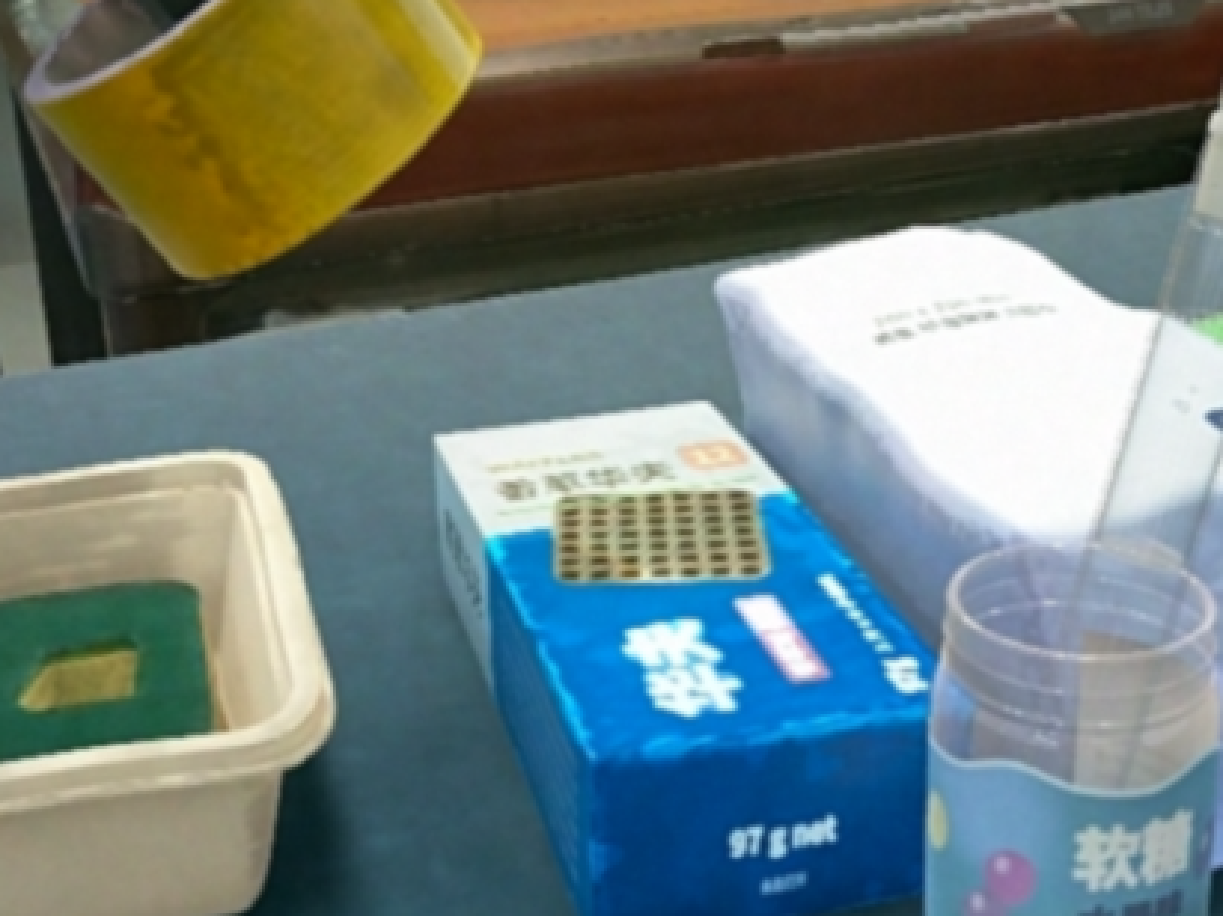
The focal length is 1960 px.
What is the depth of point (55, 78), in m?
0.44
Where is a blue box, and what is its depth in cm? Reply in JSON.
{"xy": [715, 658], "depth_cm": 48.5}
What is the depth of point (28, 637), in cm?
56.4
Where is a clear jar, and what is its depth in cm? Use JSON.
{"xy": [1084, 905], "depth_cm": 37.1}
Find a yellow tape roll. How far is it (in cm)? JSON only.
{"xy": [215, 114], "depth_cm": 40.5}
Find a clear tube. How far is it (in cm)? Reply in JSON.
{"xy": [1203, 307], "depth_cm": 36.0}
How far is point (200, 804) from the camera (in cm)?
45.9
